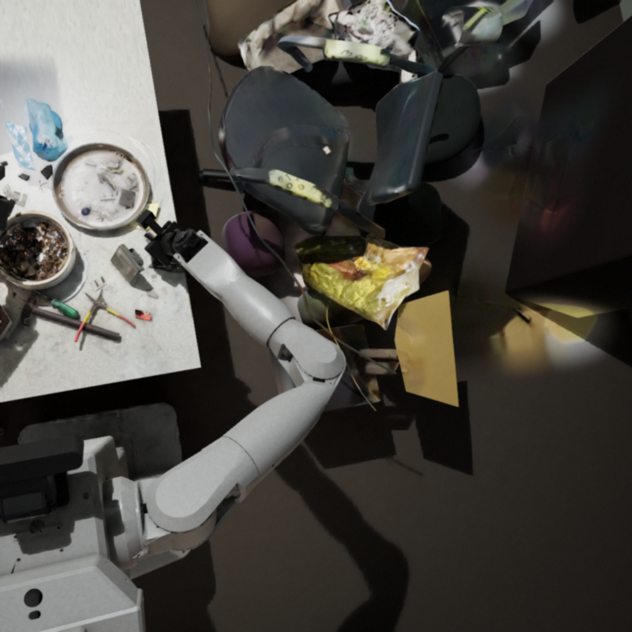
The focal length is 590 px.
1. The surface at (98,612) or the cream-white bowl at (40,215), which one's closer? Return JSON.
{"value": "surface at (98,612)"}
2. Report the depth difference of the surface at (222,128) with respect to the surface at (135,274). In cm, please. Return JSON.
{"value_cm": 46}
3. Find the depth of the surface at (205,493). In cm, please. Return JSON.
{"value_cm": 104}
